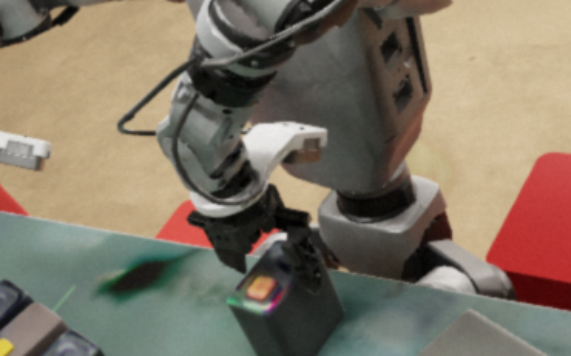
[request] Point x=349, y=151 and point x=167, y=145: which one is nearer to the camera?
[reply] point x=167, y=145
[request] is point x=477, y=330 behind point x=536, y=287 depth-wise
Answer yes or no.
[reply] no
[request] Need to know the nearer one: point x=553, y=281 or point x=314, y=139.
[reply] point x=314, y=139
[request] What's the z-distance of point x=253, y=301 from the camera?
[reply] 78.9 cm
